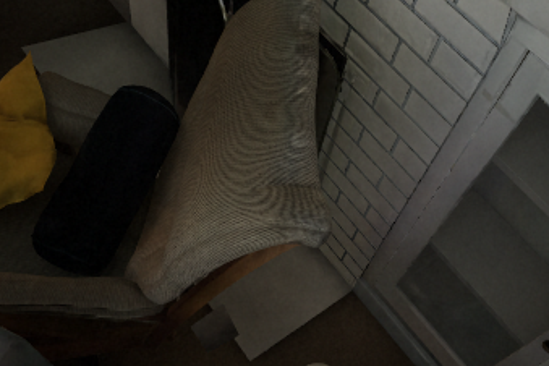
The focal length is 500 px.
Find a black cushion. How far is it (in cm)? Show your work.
Pixel: (81, 206)
Edges: (60, 267), (155, 90)
Apparent span = √((155 - 60)² + (267 - 90)²) = 201 px
Actual span ≈ 43.9 cm
Depth = focal length · actual span / apparent span = 500 · 43.9 / 201 = 109.2 cm
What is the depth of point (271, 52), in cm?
87.4
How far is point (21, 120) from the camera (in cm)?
110.8
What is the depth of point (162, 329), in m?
1.10
